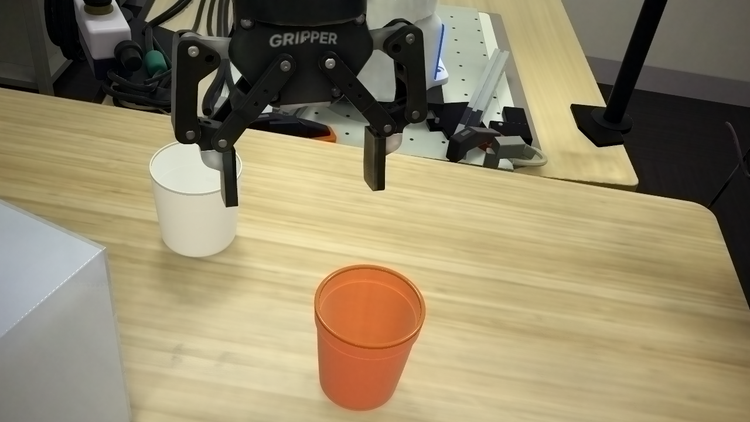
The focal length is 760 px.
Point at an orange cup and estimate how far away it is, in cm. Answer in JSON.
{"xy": [356, 346], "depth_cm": 48.3}
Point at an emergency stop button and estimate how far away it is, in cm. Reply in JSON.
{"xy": [101, 18], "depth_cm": 95.8}
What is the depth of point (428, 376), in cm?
57.5
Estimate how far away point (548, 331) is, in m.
0.625
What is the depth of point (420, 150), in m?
0.947
